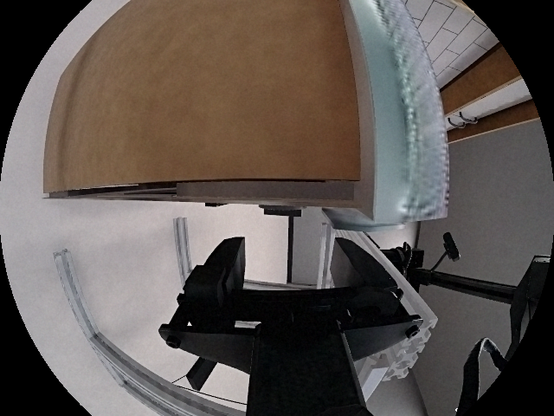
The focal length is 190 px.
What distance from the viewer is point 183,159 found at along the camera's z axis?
86 mm

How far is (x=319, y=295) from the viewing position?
0.073m

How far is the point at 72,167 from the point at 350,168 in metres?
0.260

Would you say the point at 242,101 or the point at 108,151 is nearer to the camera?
the point at 242,101

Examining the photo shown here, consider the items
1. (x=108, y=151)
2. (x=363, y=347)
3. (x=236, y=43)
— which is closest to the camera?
(x=363, y=347)

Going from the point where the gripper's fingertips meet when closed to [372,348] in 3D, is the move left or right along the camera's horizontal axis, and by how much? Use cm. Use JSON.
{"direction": "right", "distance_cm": 3.0}

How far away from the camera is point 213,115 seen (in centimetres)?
8.0

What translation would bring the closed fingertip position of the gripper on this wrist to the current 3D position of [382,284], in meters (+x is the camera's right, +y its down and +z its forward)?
(0.034, 0.001, -0.051)

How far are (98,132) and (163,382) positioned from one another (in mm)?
388

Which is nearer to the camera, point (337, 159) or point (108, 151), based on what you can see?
point (337, 159)

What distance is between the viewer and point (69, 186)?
12.5 cm

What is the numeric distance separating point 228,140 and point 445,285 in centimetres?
33.8

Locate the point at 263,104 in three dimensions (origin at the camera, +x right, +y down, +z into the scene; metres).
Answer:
(-0.006, -0.045, 0.075)

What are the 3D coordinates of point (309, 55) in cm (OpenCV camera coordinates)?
(1.5, -6.9, 6.7)

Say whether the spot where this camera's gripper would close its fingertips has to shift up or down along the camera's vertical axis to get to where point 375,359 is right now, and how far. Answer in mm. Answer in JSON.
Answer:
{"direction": "down", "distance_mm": 76}

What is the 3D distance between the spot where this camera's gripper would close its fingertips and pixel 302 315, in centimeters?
4.6

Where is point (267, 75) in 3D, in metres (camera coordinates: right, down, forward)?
(-0.004, -0.060, 0.072)

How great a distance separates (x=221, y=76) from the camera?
7.7 cm

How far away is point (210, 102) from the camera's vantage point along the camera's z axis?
0.260ft

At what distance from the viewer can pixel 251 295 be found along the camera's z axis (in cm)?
7.3

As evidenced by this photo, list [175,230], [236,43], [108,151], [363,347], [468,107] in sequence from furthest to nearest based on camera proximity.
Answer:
[175,230] → [468,107] → [108,151] → [236,43] → [363,347]

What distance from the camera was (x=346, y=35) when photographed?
0.203ft

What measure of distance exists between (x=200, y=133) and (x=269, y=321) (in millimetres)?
90

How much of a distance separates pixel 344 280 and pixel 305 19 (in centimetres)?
13.5

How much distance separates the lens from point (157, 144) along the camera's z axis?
88mm

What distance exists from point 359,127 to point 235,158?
0.054m
